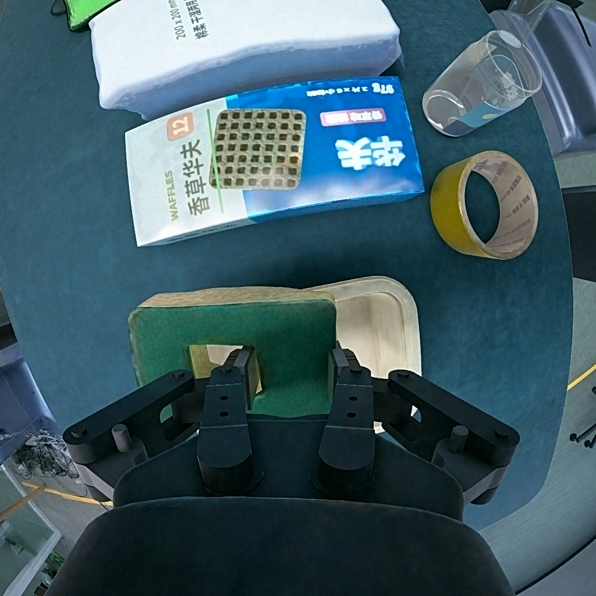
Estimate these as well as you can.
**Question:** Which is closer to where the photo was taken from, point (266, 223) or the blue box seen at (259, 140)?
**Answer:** the blue box seen at (259, 140)

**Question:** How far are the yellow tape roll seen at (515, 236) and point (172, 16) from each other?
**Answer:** 32 cm

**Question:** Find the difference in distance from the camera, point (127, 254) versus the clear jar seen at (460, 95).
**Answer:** 9 cm

